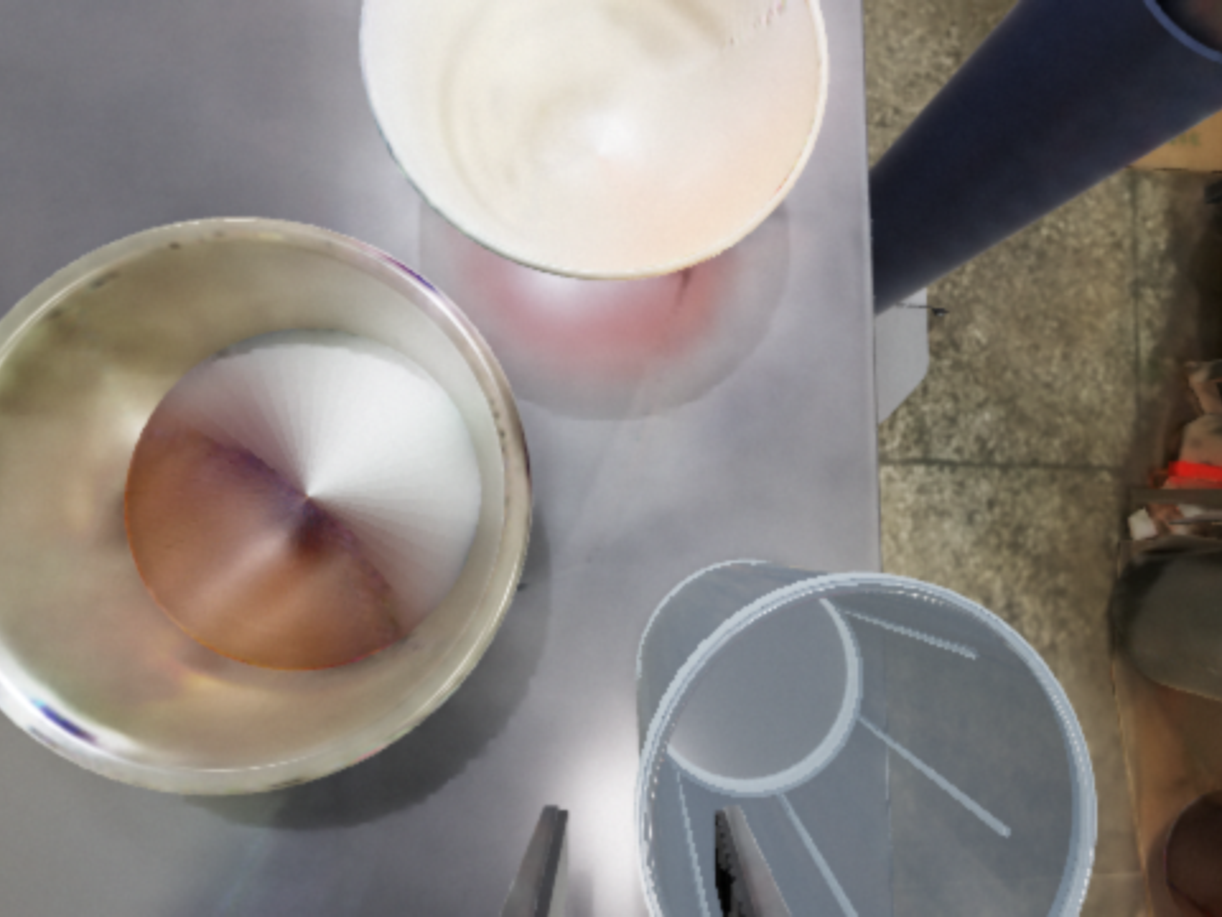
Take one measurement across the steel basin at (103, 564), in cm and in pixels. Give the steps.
Physical size ≈ 23.1 cm
Edges: (226, 217), (226, 794)
Size in the image = 794 − 217 = 577 px
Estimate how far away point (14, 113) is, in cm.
30.9
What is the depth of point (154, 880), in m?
0.29
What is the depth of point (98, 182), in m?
0.31
